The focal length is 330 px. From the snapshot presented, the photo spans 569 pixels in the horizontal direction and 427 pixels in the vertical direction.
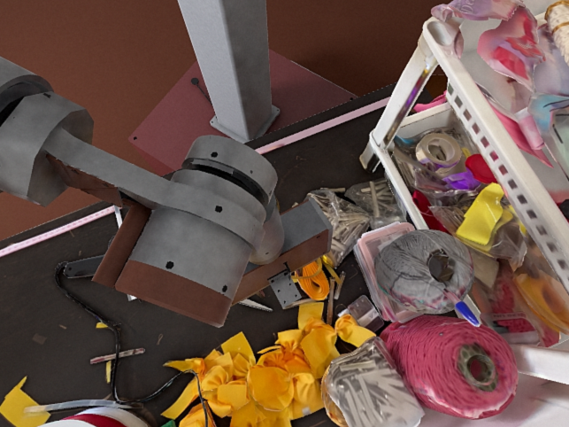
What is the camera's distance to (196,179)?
0.187 meters

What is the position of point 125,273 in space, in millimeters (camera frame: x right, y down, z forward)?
(-85, 32, 173)

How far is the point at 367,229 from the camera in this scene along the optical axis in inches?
22.05

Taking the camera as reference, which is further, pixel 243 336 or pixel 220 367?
pixel 243 336

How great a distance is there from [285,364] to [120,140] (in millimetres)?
1336

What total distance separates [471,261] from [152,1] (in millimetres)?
1955

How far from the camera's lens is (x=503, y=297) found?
42.2cm

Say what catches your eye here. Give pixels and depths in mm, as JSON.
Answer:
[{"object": "pink measuring tape", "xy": [104, 211], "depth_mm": 568}, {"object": "pink yarn cone", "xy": [456, 373], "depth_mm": 348}, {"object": "grey yarn ball", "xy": [456, 275], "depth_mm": 369}]

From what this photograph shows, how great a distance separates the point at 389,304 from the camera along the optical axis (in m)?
0.453

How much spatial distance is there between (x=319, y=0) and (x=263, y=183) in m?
1.851

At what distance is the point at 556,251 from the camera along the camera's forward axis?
11.44 inches

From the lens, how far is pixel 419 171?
53.3 cm

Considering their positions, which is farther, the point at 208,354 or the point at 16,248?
the point at 16,248

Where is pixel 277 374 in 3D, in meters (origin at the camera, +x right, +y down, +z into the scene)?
(-0.010, 0.237, 0.472)

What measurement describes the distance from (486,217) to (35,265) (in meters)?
0.703

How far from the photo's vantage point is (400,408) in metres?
0.385

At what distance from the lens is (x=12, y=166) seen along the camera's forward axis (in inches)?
6.33

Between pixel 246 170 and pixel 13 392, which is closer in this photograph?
pixel 246 170
